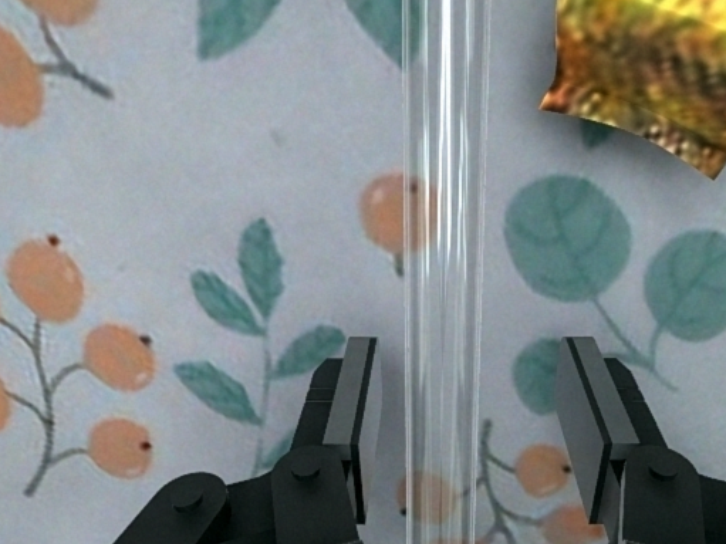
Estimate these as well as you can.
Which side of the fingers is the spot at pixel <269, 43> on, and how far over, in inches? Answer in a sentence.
The horizontal offset in the image from the tool tip to the spot at pixel <269, 43> is 1.9 in to the left.
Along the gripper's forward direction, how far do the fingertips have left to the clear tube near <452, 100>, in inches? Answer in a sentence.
The axial distance from the jaws to the clear tube near <452, 100> is 0.7 in.
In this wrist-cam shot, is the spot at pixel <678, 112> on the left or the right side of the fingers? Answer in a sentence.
In the photo, the spot at pixel <678, 112> is found to the right of the gripper.
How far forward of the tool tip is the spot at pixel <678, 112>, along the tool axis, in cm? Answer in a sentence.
The axial distance from the jaws to the spot at pixel <678, 112> is 0.7 cm.
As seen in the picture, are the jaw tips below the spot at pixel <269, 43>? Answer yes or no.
Yes.
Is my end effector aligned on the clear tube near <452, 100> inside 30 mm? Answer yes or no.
No
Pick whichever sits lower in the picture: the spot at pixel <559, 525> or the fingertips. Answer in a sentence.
The spot at pixel <559, 525> is lower in the picture.
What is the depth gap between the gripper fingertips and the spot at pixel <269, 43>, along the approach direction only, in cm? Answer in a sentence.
Along the gripper's pointing direction, the spot at pixel <269, 43> lies ahead of the fingertips by 4.3 cm.
